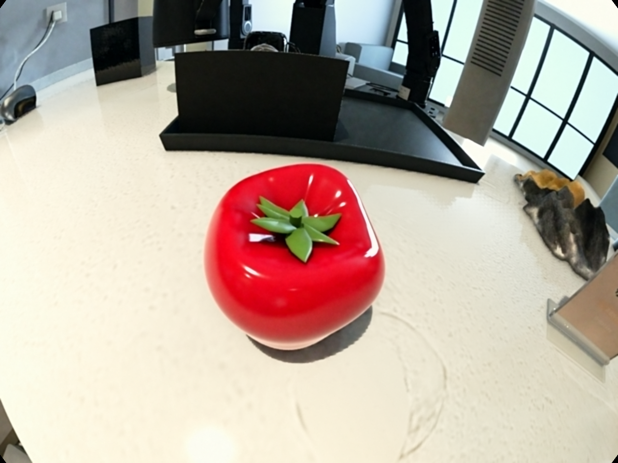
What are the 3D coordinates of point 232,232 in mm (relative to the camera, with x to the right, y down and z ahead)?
(-23, 0, 77)

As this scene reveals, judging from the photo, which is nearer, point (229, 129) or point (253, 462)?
point (253, 462)

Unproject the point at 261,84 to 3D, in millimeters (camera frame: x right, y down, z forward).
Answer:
(-43, -136, 214)

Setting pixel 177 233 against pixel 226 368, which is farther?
pixel 177 233

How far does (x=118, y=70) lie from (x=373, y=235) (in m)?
0.69

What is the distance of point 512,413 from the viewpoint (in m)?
0.09

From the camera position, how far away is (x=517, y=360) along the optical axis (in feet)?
0.38

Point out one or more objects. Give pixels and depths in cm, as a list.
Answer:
- black tray [361, 121]: 32.6 cm

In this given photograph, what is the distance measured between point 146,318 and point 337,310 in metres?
0.10

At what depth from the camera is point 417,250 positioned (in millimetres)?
174

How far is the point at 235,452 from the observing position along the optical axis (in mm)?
78

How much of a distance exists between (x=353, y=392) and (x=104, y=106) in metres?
0.52

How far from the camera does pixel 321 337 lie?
86 millimetres

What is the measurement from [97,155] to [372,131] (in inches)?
12.72

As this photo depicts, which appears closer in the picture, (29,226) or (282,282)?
(282,282)

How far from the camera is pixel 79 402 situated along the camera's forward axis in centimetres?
7.1

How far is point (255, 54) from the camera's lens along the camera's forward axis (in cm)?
19.2

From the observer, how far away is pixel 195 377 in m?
0.10
